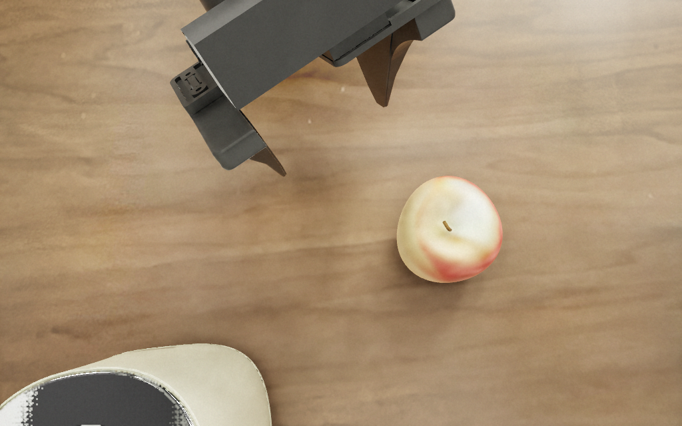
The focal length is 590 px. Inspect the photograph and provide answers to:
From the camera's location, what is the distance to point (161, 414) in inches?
10.81

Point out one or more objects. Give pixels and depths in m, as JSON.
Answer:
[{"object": "apple", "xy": [466, 226], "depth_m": 0.347}]

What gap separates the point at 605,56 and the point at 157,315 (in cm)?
36.9

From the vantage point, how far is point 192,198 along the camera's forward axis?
16.61 inches

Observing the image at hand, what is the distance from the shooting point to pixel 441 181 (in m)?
0.35

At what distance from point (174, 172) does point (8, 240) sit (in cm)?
12.8

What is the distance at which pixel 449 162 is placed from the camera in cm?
41.8

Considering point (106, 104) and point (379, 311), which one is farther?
point (106, 104)

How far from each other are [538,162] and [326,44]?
26.5 cm

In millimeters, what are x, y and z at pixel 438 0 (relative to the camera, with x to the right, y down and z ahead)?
(42, -91, 253)

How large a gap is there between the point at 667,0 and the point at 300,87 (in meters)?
0.28

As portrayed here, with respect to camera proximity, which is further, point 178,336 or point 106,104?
point 106,104

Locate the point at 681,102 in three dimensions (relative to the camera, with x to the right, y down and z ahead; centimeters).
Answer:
(24.2, -7.9, 41.8)

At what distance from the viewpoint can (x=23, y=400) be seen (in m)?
0.28

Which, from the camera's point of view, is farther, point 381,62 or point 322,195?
point 322,195

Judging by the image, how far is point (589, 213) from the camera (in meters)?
0.41

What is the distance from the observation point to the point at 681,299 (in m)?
0.39

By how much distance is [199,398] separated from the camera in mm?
291
